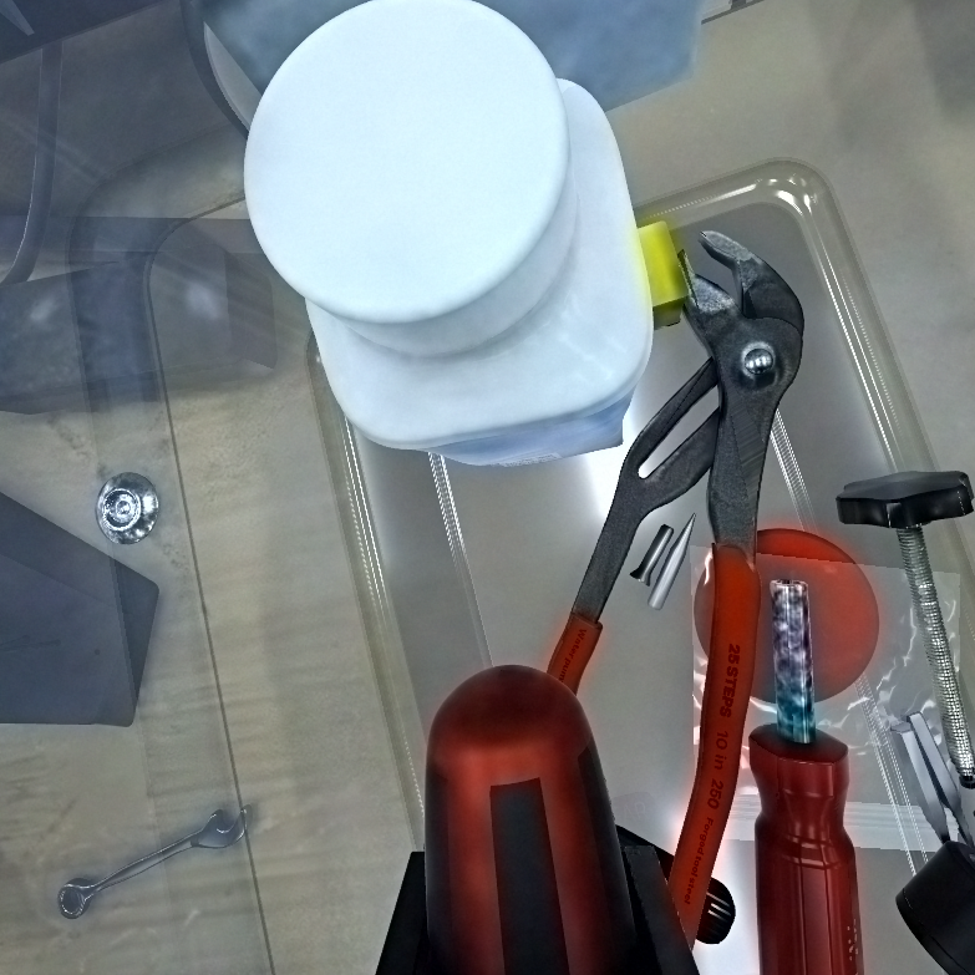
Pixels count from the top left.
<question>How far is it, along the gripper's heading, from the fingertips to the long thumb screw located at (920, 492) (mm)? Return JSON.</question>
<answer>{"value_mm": 49}</answer>
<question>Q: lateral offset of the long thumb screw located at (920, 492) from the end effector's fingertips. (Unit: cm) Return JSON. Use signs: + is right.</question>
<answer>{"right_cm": 11.4}</answer>
